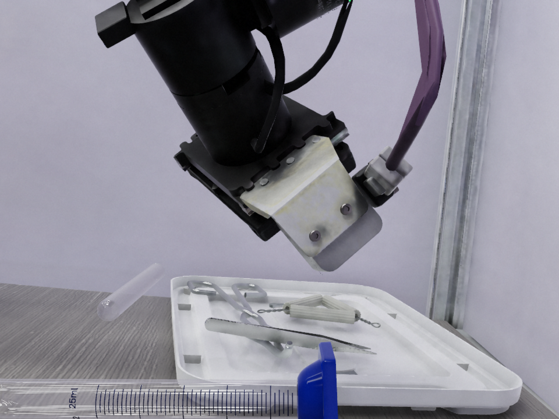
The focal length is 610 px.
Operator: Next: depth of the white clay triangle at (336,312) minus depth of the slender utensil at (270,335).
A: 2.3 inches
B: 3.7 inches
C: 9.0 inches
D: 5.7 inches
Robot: B
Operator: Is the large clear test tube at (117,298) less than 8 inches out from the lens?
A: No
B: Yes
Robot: A
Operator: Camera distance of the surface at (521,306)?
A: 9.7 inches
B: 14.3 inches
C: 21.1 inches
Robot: C
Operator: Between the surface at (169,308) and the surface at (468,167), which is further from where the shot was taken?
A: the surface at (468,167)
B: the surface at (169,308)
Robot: A
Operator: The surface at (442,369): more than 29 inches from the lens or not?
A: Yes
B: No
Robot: B
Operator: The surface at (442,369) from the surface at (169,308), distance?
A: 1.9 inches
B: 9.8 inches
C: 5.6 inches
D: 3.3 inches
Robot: B
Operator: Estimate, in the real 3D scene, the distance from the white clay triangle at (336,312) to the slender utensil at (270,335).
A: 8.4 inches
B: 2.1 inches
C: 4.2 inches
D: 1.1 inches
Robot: C
